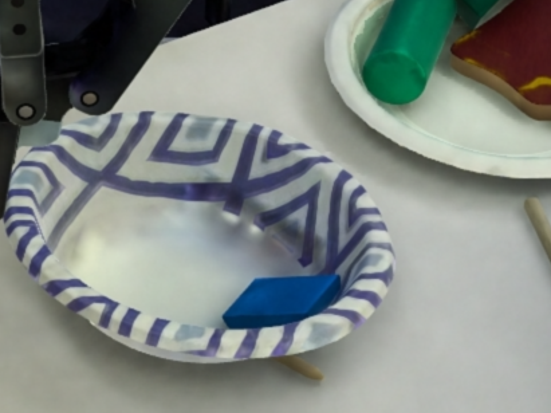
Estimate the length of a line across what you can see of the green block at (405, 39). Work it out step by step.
Real span ≈ 2.7 cm
Opposite edges: (381, 28), (438, 54)
Span in the image = √((438 − 381)² + (54 − 28)²) = 63 px
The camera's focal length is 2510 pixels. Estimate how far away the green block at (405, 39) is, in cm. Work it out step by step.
Distance = focal length × real span ÷ span in the image = 2510 × 2.7 ÷ 63 = 107.6 cm
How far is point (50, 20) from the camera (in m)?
2.376
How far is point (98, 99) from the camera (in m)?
0.718
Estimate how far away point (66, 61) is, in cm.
72.2
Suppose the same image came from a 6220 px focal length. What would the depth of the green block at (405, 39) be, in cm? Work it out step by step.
Distance = focal length × real span ÷ span in the image = 6220 × 2.7 ÷ 63 = 266.6 cm
